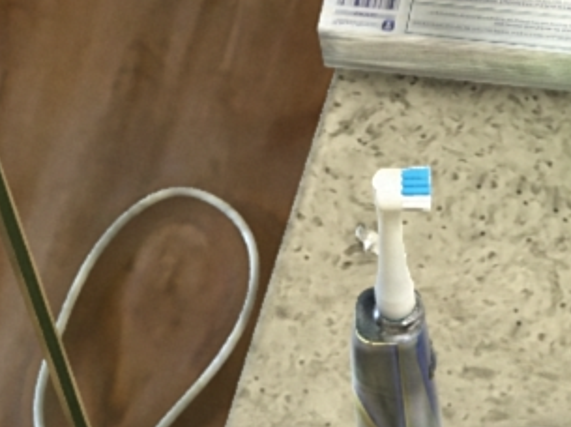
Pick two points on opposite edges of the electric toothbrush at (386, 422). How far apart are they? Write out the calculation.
True size ≈ 2.8 cm
Endpoints: (357, 426), (441, 415)
Apparent size = √((441 - 357)² + (426 - 415)²) = 85 px
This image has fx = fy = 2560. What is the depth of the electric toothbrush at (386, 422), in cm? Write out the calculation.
Distance = focal length · true size / apparent size = 2560 · 2.8 / 85 = 84.3 cm
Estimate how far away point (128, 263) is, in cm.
202.9
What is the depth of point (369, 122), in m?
1.06
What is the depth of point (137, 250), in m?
2.04
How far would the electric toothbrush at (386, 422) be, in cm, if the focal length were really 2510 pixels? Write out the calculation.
Distance = focal length · true size / apparent size = 2510 · 2.8 / 85 = 82.7 cm
